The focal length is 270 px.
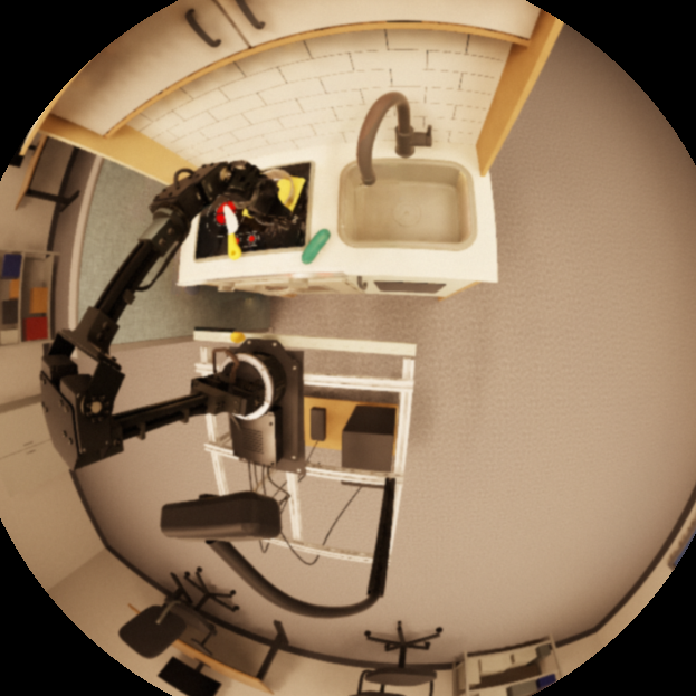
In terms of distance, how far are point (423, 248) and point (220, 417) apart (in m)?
1.307

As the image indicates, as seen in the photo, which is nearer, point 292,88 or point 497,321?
point 292,88

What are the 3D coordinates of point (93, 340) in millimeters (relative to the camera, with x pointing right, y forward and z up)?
(-190, 137, 6)

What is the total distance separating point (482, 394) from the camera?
1026 mm

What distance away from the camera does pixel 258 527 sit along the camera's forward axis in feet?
0.329

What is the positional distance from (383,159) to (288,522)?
166.2 cm

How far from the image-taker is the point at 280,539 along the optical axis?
560 mm

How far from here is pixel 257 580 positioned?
0.112 metres

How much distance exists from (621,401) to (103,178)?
83.09 inches

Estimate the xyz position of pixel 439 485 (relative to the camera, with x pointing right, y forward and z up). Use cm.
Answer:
(43.0, 110.1, -64.7)

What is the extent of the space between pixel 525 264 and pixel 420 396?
73.1 centimetres

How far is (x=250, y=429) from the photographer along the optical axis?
0.451 metres

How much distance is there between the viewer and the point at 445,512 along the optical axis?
3.640 feet

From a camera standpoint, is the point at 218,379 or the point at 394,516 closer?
the point at 218,379

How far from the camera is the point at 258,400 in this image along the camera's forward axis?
0.372 metres

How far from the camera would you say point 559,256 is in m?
0.887

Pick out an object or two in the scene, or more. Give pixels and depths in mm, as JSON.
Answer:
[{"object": "toy oven door", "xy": [259, 286], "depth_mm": 642}, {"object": "toy knife", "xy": [229, 216], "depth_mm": 473}, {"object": "green rounded cylinder", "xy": [312, 255], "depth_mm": 436}]

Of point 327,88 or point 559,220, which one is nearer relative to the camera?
point 327,88
